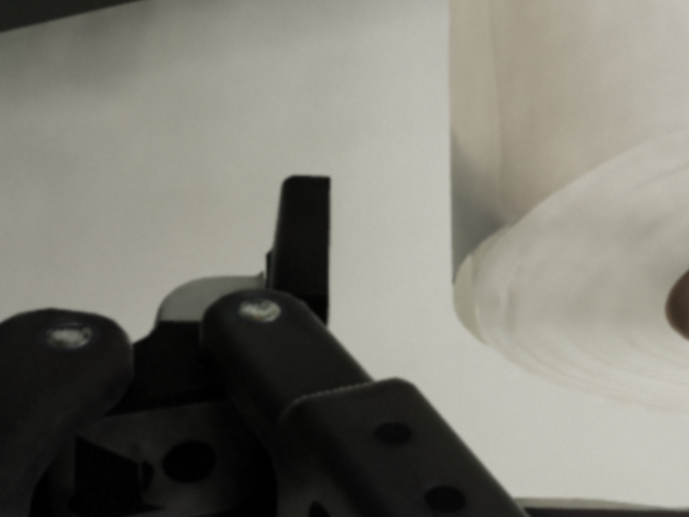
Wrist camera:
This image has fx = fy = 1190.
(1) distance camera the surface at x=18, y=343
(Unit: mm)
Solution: 114
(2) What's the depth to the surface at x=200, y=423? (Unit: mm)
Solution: 119
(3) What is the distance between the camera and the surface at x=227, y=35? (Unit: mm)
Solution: 596
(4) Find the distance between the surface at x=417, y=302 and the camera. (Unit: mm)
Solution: 493
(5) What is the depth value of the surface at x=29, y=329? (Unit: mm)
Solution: 116
